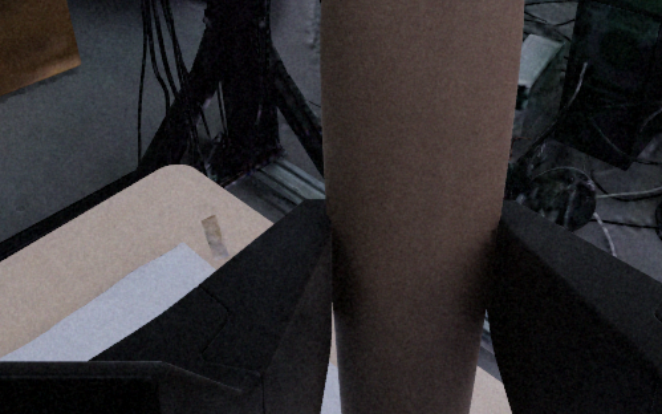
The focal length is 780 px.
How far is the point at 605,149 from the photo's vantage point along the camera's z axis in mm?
1631

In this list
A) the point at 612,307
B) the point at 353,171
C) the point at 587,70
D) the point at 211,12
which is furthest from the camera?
the point at 587,70

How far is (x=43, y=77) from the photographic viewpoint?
188.6 centimetres

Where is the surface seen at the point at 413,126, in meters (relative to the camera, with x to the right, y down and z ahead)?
(0.009, -0.009, 0.088)

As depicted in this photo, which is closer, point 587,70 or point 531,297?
point 531,297

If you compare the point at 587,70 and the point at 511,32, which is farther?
the point at 587,70

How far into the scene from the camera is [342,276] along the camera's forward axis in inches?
3.98

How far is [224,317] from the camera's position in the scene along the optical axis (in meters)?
0.071

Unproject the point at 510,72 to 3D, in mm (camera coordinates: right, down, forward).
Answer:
(21, -16, 89)

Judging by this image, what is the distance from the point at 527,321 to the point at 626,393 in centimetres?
2.4

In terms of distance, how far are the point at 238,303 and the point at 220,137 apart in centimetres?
156.1

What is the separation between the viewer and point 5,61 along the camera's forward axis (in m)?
1.817

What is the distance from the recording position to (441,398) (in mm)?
106

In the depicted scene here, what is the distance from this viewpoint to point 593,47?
4.987ft

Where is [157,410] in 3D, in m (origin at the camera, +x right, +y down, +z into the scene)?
(-0.008, 0.010, 0.038)

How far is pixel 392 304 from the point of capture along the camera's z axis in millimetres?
99

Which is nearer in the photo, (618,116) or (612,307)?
(612,307)

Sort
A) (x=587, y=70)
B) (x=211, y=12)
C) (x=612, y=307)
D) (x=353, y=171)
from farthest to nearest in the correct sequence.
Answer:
(x=587, y=70) → (x=211, y=12) → (x=353, y=171) → (x=612, y=307)

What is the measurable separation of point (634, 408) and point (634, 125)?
1.612 meters

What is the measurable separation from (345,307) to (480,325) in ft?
0.062

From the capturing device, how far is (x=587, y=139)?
5.414ft

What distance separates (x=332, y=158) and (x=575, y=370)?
0.037 metres
